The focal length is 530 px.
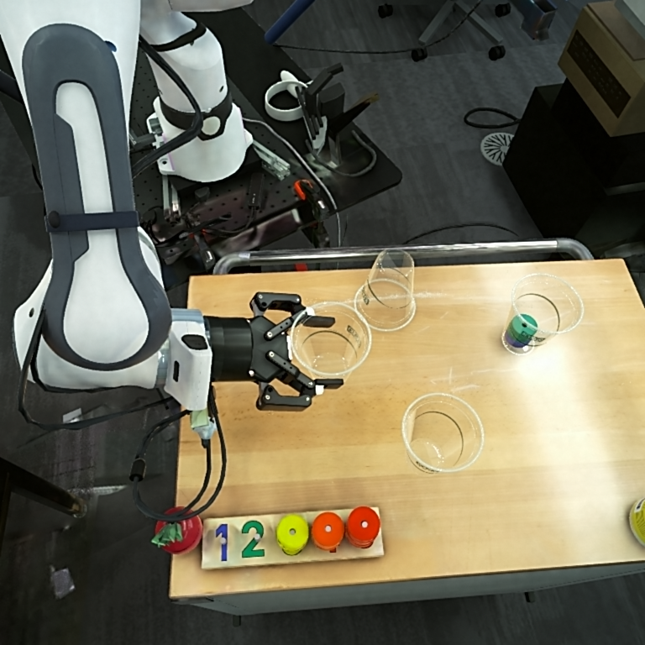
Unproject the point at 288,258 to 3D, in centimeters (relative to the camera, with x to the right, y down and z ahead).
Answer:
(-5.7, -10.7, 89.0)

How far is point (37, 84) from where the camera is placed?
35.5 cm

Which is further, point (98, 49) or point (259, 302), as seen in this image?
point (259, 302)

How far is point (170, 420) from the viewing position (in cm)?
57.6

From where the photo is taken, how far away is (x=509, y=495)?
0.685 meters

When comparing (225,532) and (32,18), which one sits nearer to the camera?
(32,18)

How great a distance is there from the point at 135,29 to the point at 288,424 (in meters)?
0.488

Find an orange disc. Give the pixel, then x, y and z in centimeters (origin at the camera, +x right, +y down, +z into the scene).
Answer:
[324, 537], at (0.2, 24.2, 60.2)

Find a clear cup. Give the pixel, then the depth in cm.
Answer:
(336, 332), 68.5 cm

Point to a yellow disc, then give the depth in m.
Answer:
(285, 525), 0.617 m

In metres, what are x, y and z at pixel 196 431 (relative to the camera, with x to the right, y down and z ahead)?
(-0.149, 0.129, 0.636)

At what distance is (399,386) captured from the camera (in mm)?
755

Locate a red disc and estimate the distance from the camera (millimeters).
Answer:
(369,532), 597 millimeters

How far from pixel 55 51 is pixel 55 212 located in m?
0.105

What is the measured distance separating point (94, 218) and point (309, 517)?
1.431 ft

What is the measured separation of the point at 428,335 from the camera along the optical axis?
79.8 cm

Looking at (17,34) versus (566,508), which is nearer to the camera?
(17,34)

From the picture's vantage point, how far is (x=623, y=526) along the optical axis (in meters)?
0.671

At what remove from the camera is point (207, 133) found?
89.7cm

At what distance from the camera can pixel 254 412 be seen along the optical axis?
72.9 centimetres

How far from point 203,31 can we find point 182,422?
58.1 cm
